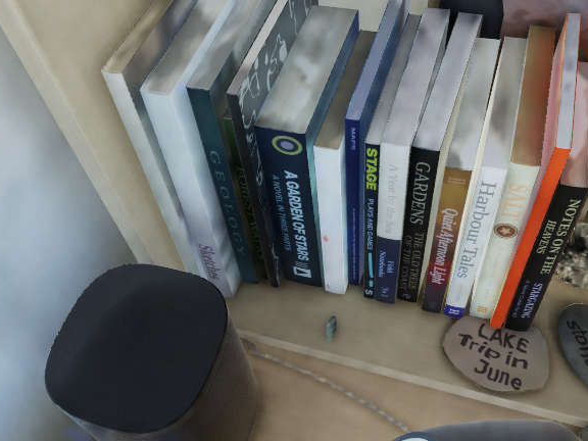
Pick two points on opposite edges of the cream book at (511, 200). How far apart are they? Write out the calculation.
Physical size ≈ 24.5 cm
Edges: (486, 318), (550, 27)
Size in pixels = √((550 − 486)² + (318 − 27)²) = 298 px
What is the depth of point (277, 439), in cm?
54.4
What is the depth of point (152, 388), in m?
0.413
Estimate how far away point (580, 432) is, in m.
0.511
